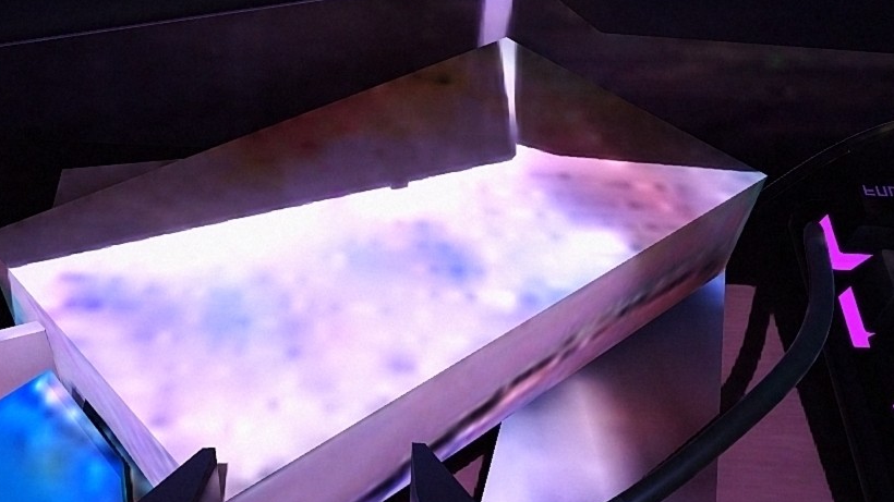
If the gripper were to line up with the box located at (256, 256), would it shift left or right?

Left, I think.

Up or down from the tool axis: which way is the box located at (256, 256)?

In the gripper frame, the vertical direction toward the box located at (256, 256) is up.

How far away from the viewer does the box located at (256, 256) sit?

The box located at (256, 256) sits about 15.9 cm away.

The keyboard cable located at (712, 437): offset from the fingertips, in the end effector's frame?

The fingertips will meet the keyboard cable located at (712, 437) after a gripper-frame move of 6.9 cm right, 1.3 cm down and 2.9 cm forward.

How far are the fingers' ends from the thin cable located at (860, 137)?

I'd put it at 20.0 cm.

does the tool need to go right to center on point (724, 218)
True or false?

true

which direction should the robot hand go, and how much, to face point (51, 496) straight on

That's 4.7 cm left and 1.8 cm down.

